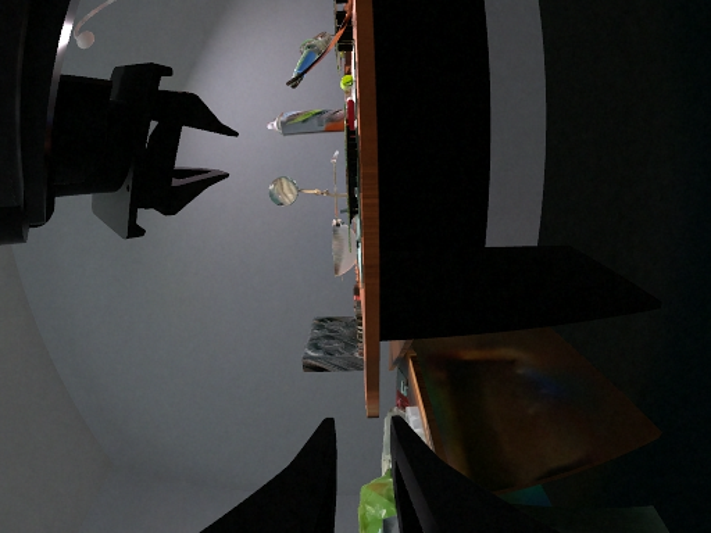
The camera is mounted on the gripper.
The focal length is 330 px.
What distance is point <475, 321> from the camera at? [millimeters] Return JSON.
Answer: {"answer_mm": 589}
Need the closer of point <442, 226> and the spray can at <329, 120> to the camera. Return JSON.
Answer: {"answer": "spray can at <329, 120>"}
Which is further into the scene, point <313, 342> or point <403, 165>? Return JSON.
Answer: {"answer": "point <403, 165>"}
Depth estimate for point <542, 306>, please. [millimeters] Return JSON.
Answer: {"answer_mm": 624}
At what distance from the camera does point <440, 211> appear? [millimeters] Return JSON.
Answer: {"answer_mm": 942}
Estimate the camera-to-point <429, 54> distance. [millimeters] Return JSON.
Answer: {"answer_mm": 779}
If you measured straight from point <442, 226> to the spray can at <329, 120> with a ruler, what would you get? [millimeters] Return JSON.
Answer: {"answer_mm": 524}
